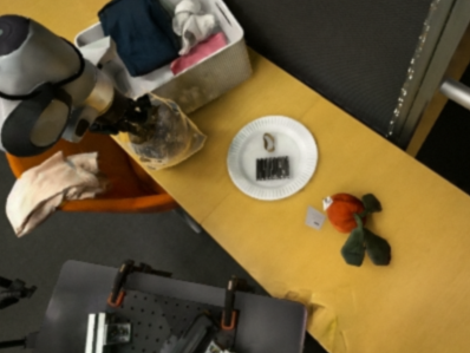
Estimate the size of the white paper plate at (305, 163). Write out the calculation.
Real span ~ 22.5 cm
Edge pixels: (228, 157), (317, 157)
Span in the image = 317 - 228 = 89 px
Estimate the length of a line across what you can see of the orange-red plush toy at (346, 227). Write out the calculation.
Real span ~ 15.0 cm
Edge pixels: (346, 193), (348, 264)
Span in the image = sqrt((348 - 346)**2 + (264 - 193)**2) = 71 px
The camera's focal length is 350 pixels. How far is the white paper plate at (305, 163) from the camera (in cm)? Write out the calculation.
Depth = focal length * real span / span in the image = 350 * 22.5 / 89 = 88.5 cm
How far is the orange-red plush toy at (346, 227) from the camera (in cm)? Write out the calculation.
Depth = focal length * real span / span in the image = 350 * 15.0 / 71 = 73.9 cm
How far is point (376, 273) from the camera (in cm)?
74.2
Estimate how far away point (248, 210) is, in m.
0.836
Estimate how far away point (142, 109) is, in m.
0.670
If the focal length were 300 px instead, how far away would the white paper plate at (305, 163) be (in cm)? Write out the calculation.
Depth = focal length * real span / span in the image = 300 * 22.5 / 89 = 75.8 cm
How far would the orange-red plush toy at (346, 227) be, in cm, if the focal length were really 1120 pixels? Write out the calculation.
Depth = focal length * real span / span in the image = 1120 * 15.0 / 71 = 236.6 cm
